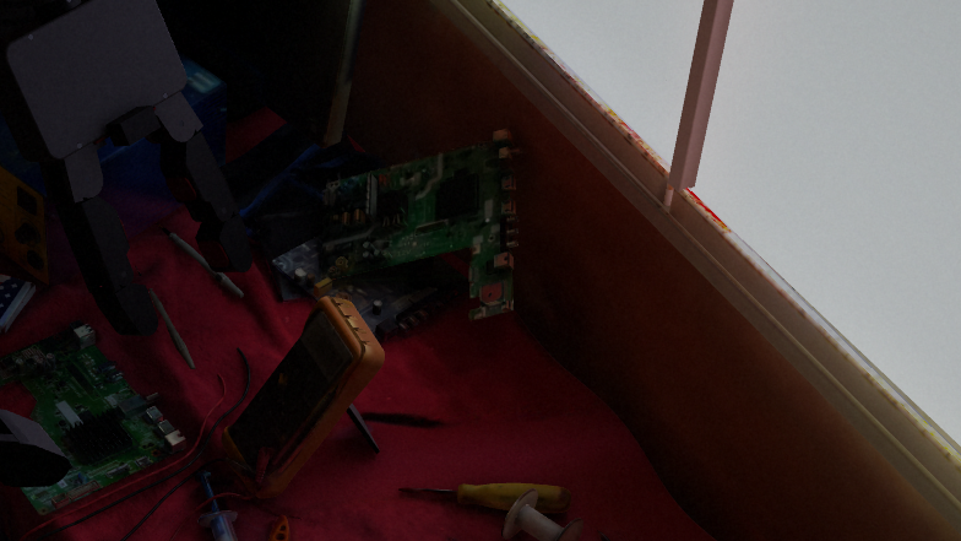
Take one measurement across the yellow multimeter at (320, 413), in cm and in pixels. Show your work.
Actual size ≈ 19.1 cm
Opposite edges: (260, 497), (376, 338)
Size in the image = sqrt((376 - 260)^2 + (497 - 338)^2) = 197 px
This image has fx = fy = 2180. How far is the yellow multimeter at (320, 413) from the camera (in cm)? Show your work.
Distance from the camera = focal length * actual size / size in the image = 2180 * 19.1 / 197 = 211.4 cm
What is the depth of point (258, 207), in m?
2.313
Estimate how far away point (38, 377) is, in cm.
212.8
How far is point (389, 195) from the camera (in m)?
2.251
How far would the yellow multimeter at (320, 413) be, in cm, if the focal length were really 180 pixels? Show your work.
Distance from the camera = focal length * actual size / size in the image = 180 * 19.1 / 197 = 17.5 cm
